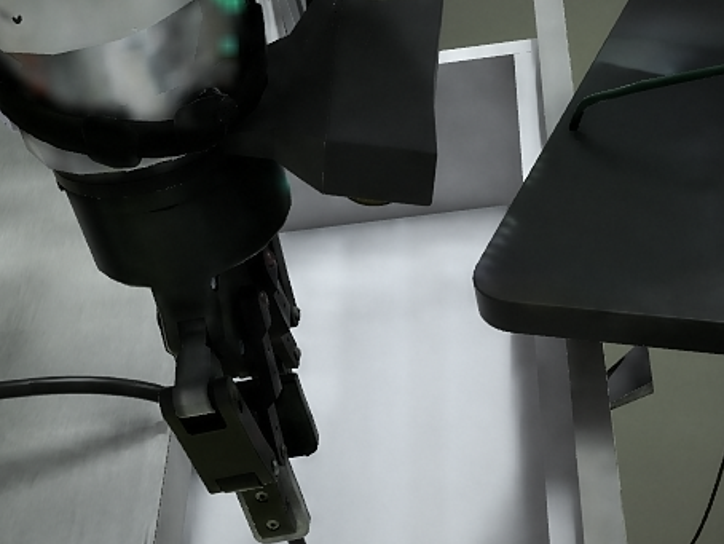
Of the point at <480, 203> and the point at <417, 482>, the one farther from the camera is the point at <480, 203>.
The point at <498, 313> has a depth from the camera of 39 inches.
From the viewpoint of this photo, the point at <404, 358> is 51 inches away.
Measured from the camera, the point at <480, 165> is 55 inches away.
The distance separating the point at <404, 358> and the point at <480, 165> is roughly 7 inches.
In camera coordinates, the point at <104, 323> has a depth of 41 inches.
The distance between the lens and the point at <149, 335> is 41 inches.
